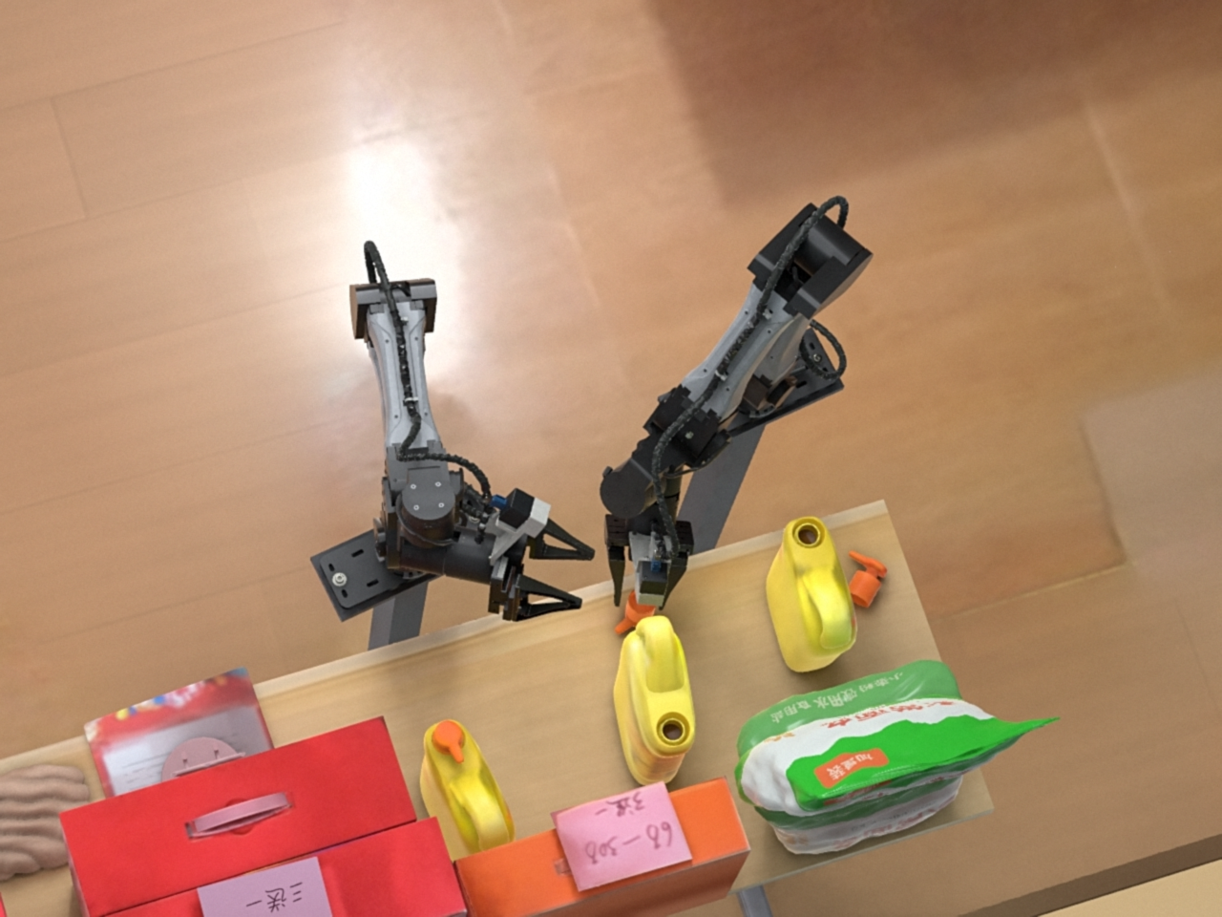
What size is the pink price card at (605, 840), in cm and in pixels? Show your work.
Actual span: about 13.1 cm
Edges: (565, 852), (677, 819)
Apparent span = sqrt((677 - 565)^2 + (852 - 819)^2) = 117 px
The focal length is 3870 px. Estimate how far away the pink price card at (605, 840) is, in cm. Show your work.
Depth = focal length * actual span / apparent span = 3870 * 13.1 / 117 = 433.3 cm
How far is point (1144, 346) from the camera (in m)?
5.462
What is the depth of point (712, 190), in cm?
547.4
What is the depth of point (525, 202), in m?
5.442
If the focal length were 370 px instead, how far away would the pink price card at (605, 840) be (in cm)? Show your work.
Depth = focal length * actual span / apparent span = 370 * 13.1 / 117 = 41.4 cm
